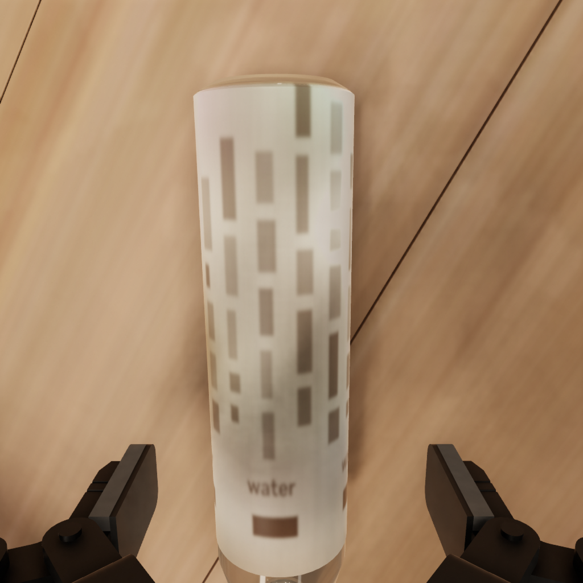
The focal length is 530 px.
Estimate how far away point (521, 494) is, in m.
0.224
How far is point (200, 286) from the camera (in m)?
0.202
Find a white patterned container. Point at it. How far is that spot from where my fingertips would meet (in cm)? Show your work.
Where the fingertips would meet: pixel (291, 459), depth ≈ 17.2 cm
White patterned container: pixel (291, 176), depth ≈ 14.4 cm
Ahead = object depth - fingertip depth = 14.4 - 17.2 = -2.8 cm
Right of the fingertips ≈ 0.0 cm
Down from the fingertips ≈ -8.6 cm
Distance = sqrt(ahead^2 + right^2 + down^2) = sqrt((-2.8)^2 + 0.0^2 + (-8.6)^2) = 9.0 cm
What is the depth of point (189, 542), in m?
0.230
